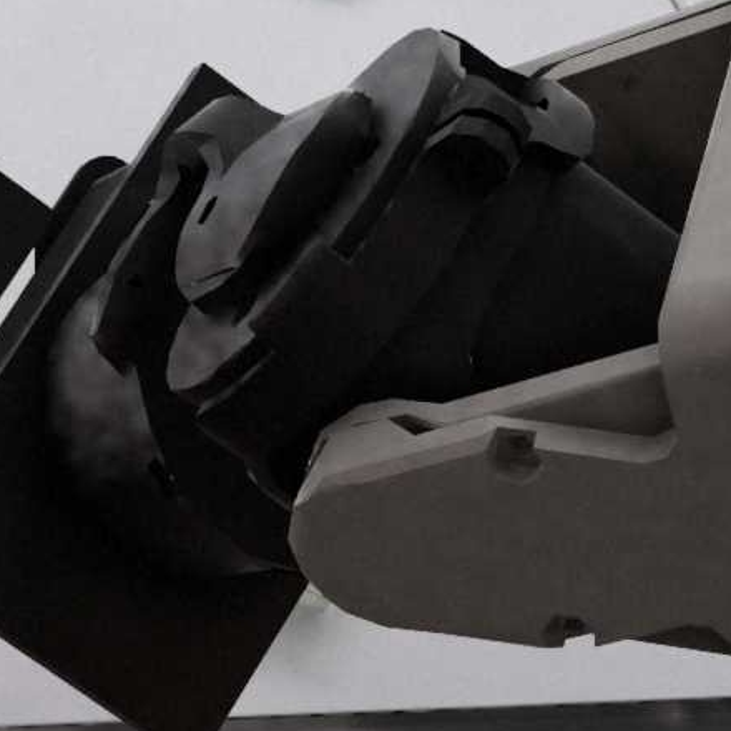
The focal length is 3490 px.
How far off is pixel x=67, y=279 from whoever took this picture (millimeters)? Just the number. 592
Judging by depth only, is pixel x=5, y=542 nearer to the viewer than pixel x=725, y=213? No
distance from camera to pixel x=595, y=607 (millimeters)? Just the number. 451
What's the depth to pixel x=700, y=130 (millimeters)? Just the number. 500
